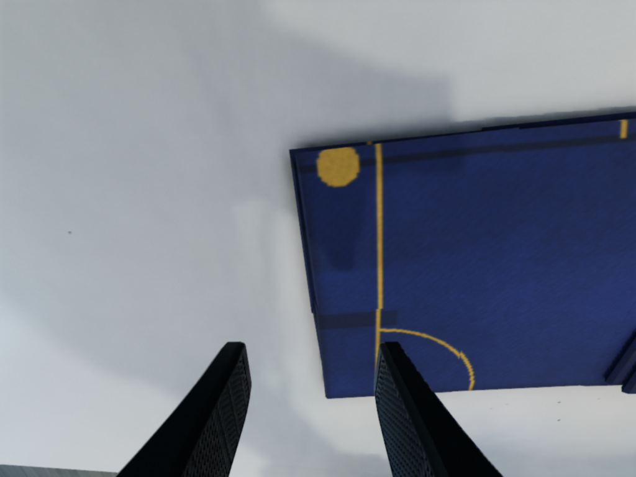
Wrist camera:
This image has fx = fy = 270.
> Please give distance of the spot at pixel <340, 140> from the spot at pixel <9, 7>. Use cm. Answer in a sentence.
The direct distance between the spot at pixel <340, 140> and the spot at pixel <9, 7> works out to 11.5 centimetres.
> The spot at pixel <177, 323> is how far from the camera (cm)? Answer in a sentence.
From the look of it, the spot at pixel <177, 323> is 14.6 centimetres from the camera.
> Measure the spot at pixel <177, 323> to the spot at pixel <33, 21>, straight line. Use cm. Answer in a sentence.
Measured point to point, the spot at pixel <177, 323> and the spot at pixel <33, 21> are 13.3 centimetres apart.
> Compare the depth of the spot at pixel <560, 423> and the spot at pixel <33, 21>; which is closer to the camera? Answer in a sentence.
Between the spot at pixel <560, 423> and the spot at pixel <33, 21>, the one that comes first in depth is the spot at pixel <33, 21>.
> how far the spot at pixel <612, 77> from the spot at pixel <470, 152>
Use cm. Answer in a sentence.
Measured point to point, the spot at pixel <612, 77> and the spot at pixel <470, 152> are 5.5 centimetres apart.
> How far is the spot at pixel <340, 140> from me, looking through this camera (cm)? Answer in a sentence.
The spot at pixel <340, 140> has a depth from the camera of 10.4 centimetres.
